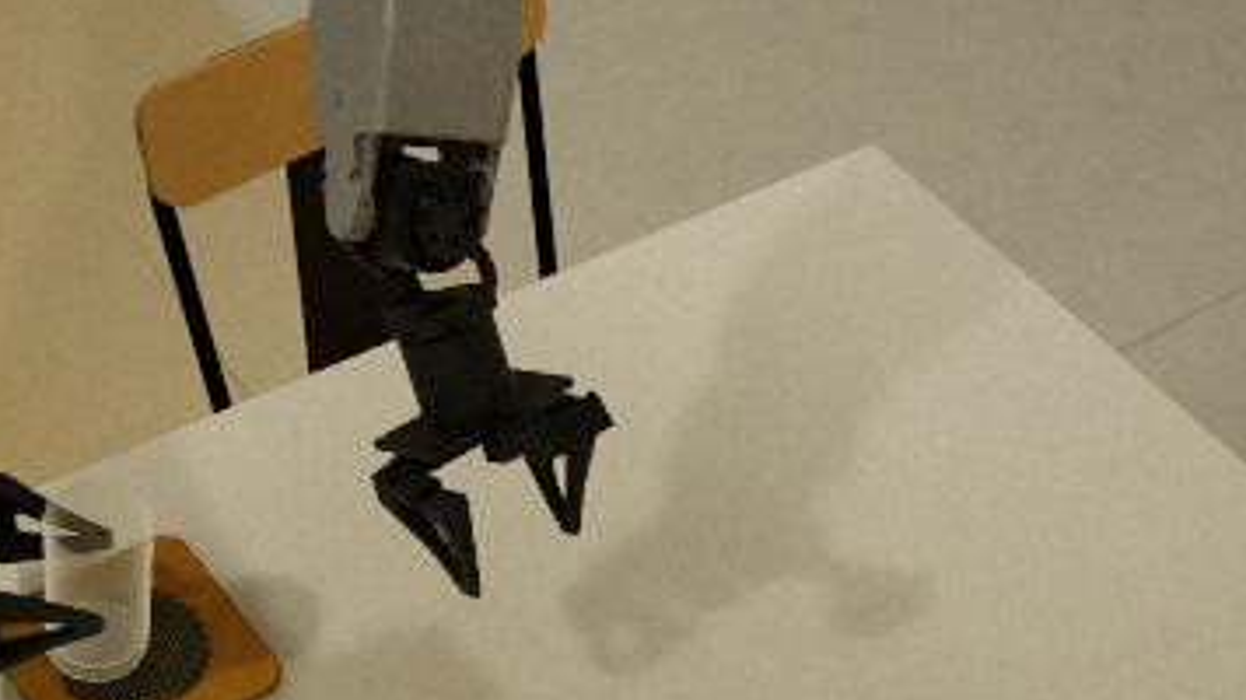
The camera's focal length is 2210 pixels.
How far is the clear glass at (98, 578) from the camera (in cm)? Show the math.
Physical size ≈ 12.8 cm
Edges: (98, 476), (98, 681)
Size in pixels = 681 − 476 = 205 px
Distance from the camera = focal length × physical size ÷ size in pixels = 2210 × 12.8 ÷ 205 = 138.0 cm
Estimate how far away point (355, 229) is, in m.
1.20
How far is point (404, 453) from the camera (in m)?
1.25
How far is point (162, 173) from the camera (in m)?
1.64
